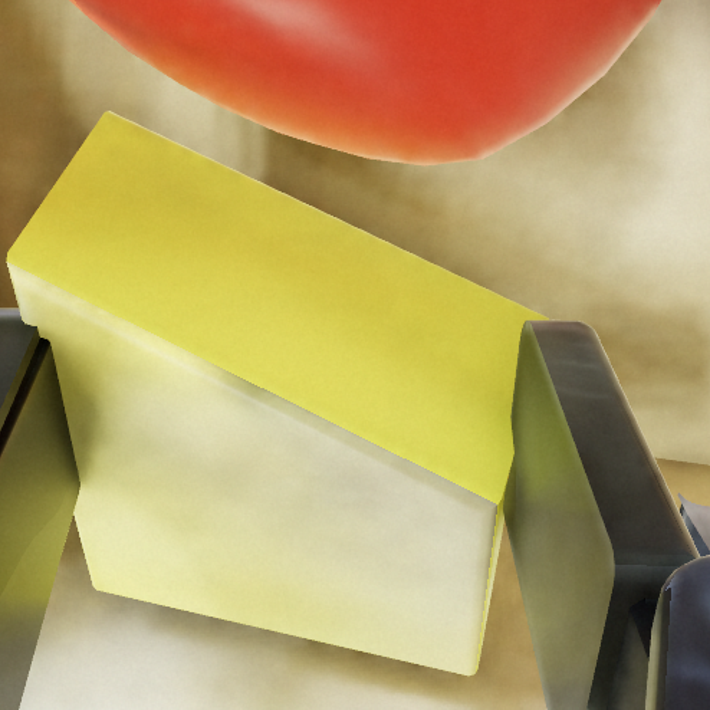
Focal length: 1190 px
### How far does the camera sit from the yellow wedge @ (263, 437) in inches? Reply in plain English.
The distance between the lens and the yellow wedge @ (263, 437) is 4 inches.

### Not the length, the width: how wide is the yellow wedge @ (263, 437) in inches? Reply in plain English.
Edge to edge, the yellow wedge @ (263, 437) spans 2 inches.

